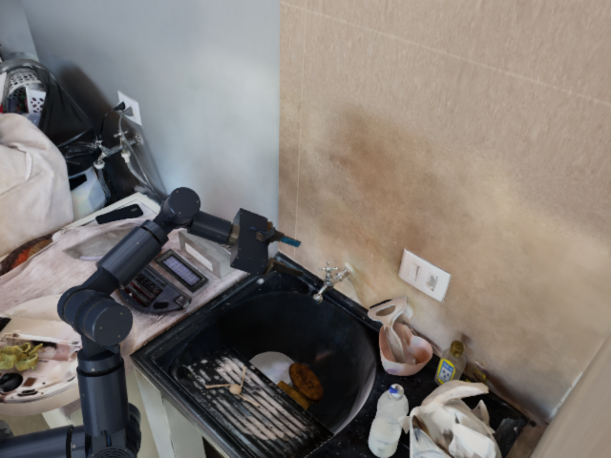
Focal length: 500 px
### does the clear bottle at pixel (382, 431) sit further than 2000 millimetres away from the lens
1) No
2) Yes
1

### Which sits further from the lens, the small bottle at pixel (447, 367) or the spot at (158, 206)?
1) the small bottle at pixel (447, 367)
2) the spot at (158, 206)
2

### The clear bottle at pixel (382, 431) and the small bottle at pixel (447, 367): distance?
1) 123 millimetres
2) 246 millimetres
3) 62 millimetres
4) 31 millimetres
2

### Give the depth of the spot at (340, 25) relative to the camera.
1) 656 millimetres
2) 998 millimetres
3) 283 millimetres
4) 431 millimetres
2

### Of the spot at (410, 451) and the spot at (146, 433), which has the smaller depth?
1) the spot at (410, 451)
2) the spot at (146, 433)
1

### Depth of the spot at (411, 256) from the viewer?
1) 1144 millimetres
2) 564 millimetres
1

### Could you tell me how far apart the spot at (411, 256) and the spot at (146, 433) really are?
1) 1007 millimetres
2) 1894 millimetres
1

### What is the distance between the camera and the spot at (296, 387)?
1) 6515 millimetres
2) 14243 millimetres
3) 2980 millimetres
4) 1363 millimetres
4

